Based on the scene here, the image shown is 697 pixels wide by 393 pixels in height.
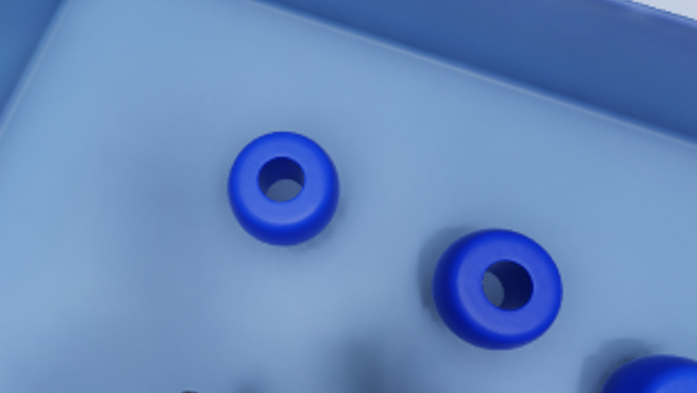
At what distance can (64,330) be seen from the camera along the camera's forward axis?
0.15m

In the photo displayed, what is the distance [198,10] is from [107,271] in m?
0.08

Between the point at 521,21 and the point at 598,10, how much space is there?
0.02m

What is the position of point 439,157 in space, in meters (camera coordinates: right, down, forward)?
(0.024, -0.011, 0.162)

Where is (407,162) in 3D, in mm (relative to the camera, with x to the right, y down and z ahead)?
(16, -9, 161)

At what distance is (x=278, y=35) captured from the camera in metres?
0.17

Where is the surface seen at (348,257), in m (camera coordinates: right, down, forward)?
(0.000, 0.016, 0.155)

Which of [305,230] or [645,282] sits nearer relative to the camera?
[305,230]

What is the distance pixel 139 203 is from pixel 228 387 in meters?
0.05

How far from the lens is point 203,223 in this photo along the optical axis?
0.15m

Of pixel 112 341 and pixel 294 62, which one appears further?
pixel 294 62

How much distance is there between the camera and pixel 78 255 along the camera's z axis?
0.494ft

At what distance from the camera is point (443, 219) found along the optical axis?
15.8 centimetres

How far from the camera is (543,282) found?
134 millimetres

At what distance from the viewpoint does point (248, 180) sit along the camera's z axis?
13.6 cm

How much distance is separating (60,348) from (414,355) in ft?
0.30

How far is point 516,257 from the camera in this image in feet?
0.44

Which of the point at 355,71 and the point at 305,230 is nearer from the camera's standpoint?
the point at 305,230

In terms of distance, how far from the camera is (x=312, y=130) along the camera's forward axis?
16.2cm

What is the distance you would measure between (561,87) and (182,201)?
0.11 m

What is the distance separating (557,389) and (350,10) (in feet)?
0.36
